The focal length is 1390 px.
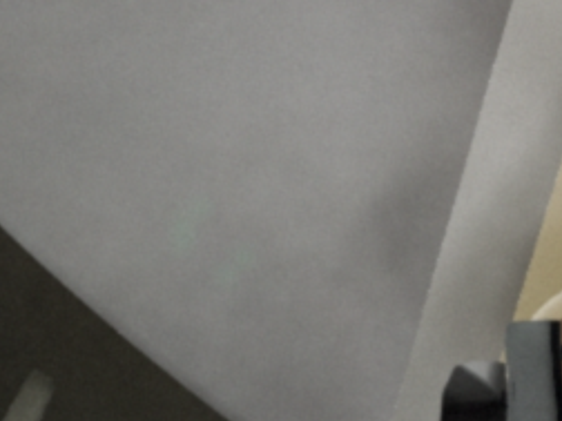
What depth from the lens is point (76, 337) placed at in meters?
1.07

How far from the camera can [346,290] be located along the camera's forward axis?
10.68 inches

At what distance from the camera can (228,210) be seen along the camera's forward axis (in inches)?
10.59

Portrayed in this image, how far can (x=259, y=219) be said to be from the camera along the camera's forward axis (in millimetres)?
269

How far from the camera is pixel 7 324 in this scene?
3.512ft

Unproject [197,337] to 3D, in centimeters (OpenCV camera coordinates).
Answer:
(-1.6, 2.5, 27.9)

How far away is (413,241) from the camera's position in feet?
0.87

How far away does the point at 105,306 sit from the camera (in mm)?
279

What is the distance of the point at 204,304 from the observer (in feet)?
0.91

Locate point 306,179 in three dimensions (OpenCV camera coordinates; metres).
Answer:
(0.005, -0.006, 0.265)

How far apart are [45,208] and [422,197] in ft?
0.24

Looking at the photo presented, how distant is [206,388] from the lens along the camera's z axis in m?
0.28

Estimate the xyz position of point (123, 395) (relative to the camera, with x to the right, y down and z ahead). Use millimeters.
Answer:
(-118, 139, 1077)
